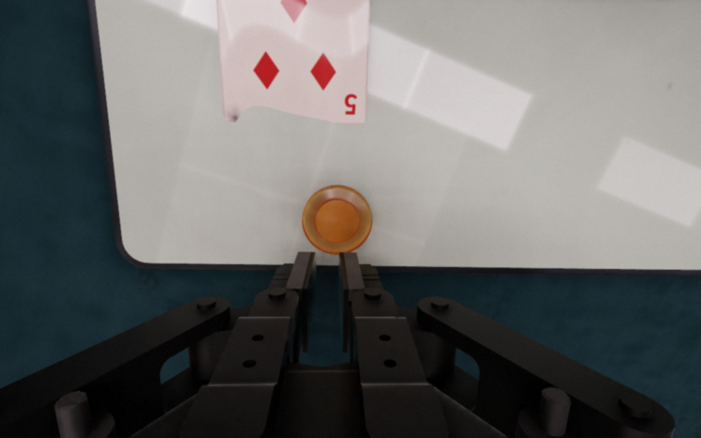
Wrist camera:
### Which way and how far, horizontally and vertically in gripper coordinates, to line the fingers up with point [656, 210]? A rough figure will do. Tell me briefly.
Move 14 cm to the right and 2 cm up.

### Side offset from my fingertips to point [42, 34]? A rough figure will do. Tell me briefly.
Probably 11 cm to the left.

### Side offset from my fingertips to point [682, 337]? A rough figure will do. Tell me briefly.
Probably 17 cm to the right.

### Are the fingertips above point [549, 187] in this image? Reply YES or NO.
NO.

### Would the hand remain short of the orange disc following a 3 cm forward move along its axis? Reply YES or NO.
NO

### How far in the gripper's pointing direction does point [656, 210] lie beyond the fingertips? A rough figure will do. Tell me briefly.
It's 2 cm.

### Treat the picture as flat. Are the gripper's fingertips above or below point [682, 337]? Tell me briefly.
In the picture, the gripper's fingertips are above point [682, 337].

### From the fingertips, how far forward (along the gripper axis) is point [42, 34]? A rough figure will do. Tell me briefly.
Approx. 3 cm.

